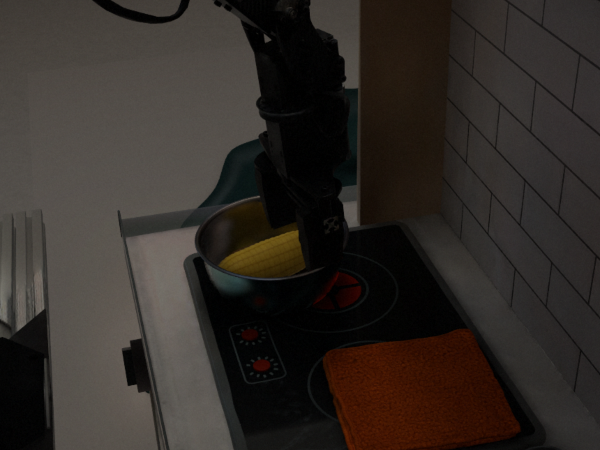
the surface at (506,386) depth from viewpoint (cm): 64
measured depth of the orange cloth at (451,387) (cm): 63
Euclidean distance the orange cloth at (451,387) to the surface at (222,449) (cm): 16
